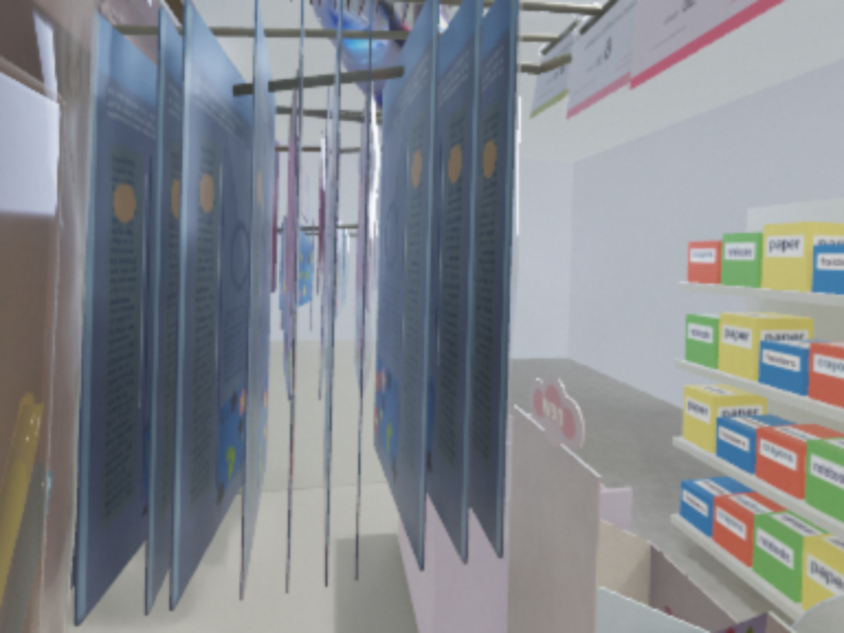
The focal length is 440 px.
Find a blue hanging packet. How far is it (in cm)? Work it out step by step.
Position in the image: (407, 282)
Endpoints: (398, 514), (411, 28)
Span in pixels = √((411 - 398)² + (514 - 28)²) = 486 px
Real span ≈ 18.8 cm
Distance = focal length × real span / span in pixels = 440 × 18.8 / 486 = 17.0 cm
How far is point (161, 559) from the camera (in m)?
0.147
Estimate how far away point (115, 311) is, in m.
0.149
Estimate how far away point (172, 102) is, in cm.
14.6
